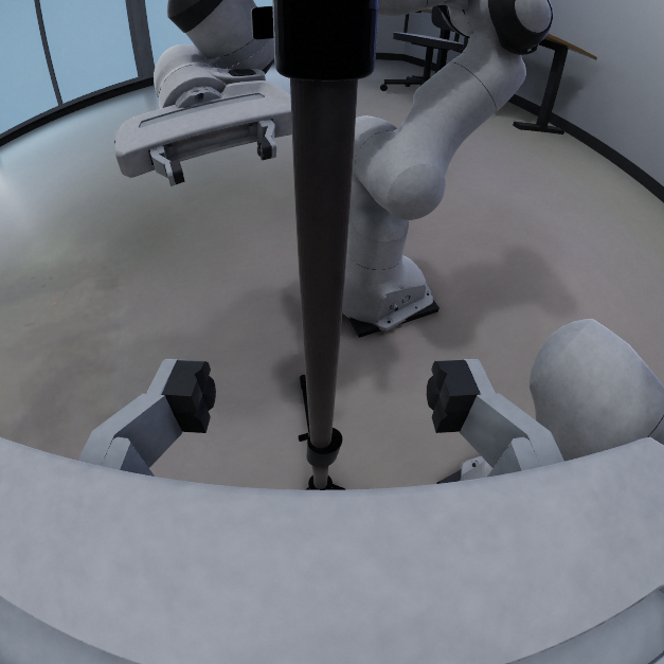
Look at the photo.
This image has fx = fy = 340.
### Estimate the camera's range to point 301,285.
Somewhere near 15 cm.

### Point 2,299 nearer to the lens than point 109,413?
no

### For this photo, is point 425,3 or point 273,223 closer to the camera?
Point 425,3 sits closer.

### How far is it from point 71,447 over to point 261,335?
roughly 48 cm

